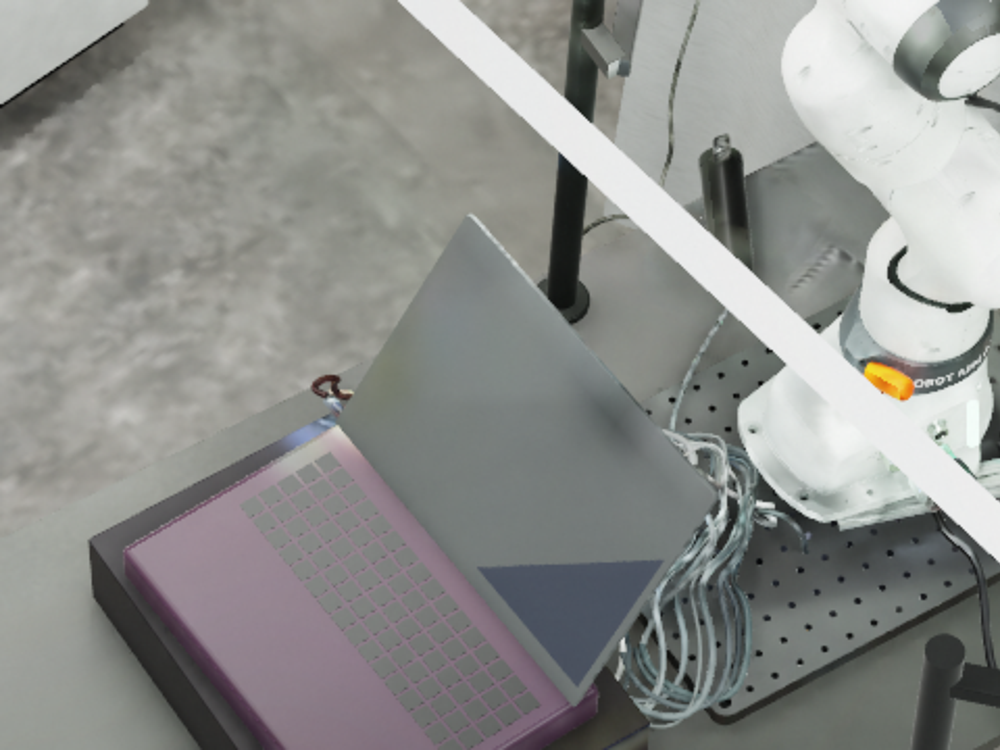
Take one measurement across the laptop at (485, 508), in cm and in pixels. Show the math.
Real size ≈ 41.5 cm
Edge pixels: (253, 735), (618, 379)
Size in the image = sqrt((618 - 253)^2 + (735 - 379)^2) = 510 px
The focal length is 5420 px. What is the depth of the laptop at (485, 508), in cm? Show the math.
Distance from the camera = focal length * real size / size in the image = 5420 * 41.5 / 510 = 441.0 cm
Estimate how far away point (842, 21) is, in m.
4.147
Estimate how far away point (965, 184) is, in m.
4.353
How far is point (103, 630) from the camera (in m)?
4.597
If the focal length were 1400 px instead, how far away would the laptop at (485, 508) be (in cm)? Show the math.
Distance from the camera = focal length * real size / size in the image = 1400 * 41.5 / 510 = 113.9 cm
